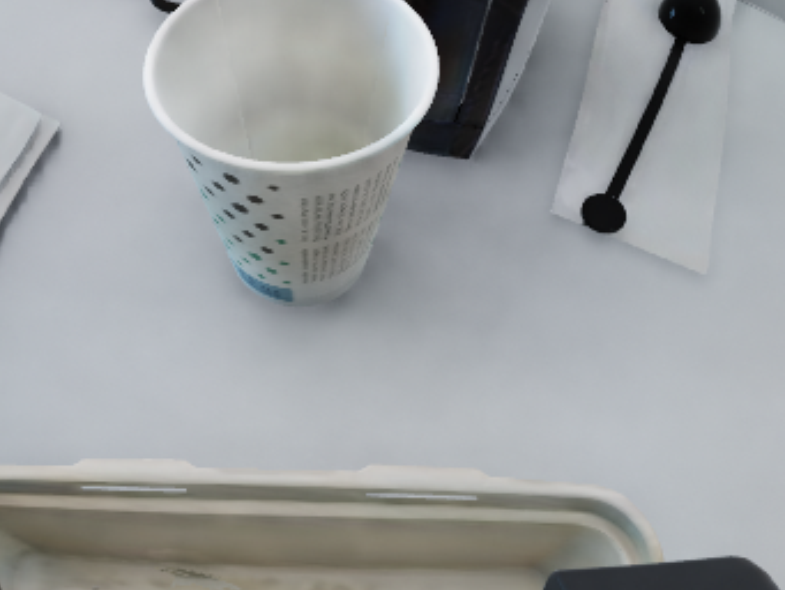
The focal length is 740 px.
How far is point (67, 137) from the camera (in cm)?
34.3
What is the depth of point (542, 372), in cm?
29.2
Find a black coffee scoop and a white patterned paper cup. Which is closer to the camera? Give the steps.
Black coffee scoop: at (700, 21), depth ≈ 35.4 cm
White patterned paper cup: at (311, 118), depth ≈ 28.7 cm
Compare the depths: 28.7 < 35.4
Answer: white patterned paper cup
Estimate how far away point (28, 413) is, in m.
0.289
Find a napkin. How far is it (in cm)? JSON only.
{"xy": [622, 93], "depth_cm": 34.8}
